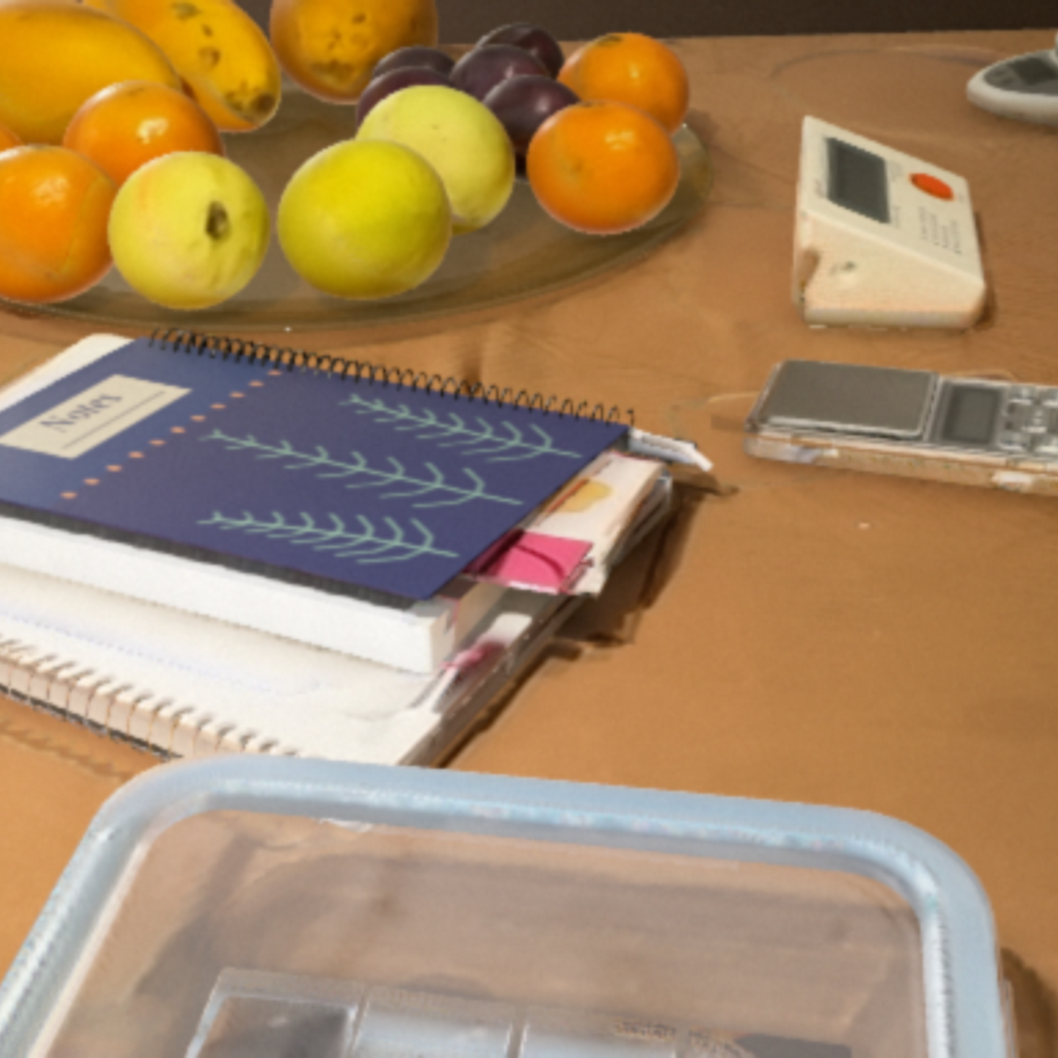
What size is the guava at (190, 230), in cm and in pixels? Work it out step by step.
True size ~ 7.0 cm
Opposite edges: (108, 230), (269, 230)
Size in the image = 269 - 108 = 161 px
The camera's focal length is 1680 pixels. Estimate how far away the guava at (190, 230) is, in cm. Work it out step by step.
Depth = focal length * true size / size in the image = 1680 * 7.0 / 161 = 73.0 cm
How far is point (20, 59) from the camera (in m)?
0.884
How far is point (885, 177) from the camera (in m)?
0.749
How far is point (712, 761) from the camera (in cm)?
47.7
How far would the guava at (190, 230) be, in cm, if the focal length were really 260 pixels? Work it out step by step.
Depth = focal length * true size / size in the image = 260 * 7.0 / 161 = 11.3 cm
